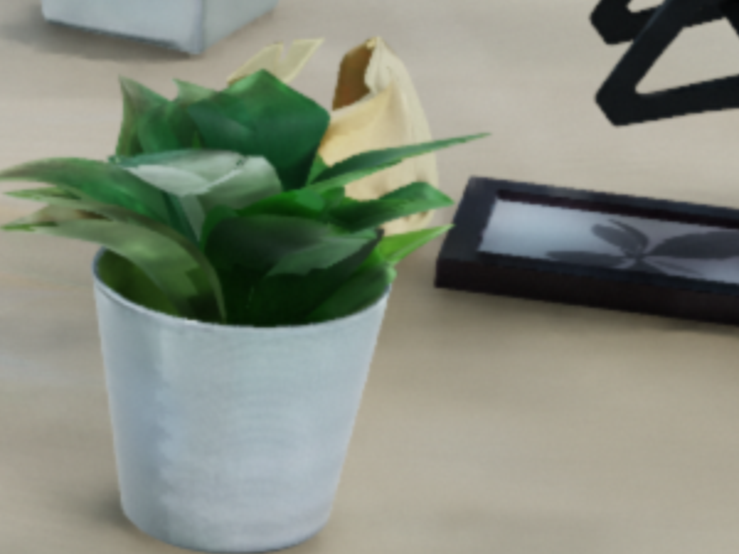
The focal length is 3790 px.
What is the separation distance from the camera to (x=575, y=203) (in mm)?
1753

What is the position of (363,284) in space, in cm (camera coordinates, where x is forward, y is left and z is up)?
(141.3, 0.2, -0.3)

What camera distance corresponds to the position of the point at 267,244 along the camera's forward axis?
1364mm

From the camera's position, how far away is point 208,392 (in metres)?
1.368

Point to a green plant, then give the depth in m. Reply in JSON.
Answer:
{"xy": [262, 311], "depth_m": 1.400}

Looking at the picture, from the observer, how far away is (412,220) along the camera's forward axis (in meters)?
1.688

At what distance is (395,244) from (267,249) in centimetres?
7.7

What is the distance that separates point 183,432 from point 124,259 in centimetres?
8.6

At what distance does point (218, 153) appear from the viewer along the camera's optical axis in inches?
53.08

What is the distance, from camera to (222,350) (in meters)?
1.358

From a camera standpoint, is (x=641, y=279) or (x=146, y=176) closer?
(x=146, y=176)

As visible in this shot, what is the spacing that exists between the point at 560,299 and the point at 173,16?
0.371 meters

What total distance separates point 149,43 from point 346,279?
22.99 inches

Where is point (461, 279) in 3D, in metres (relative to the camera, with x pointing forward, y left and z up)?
(1.671, -0.041, -0.001)

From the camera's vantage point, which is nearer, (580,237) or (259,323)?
(259,323)

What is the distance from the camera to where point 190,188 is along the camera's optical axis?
4.484 ft

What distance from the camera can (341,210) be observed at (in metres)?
1.357
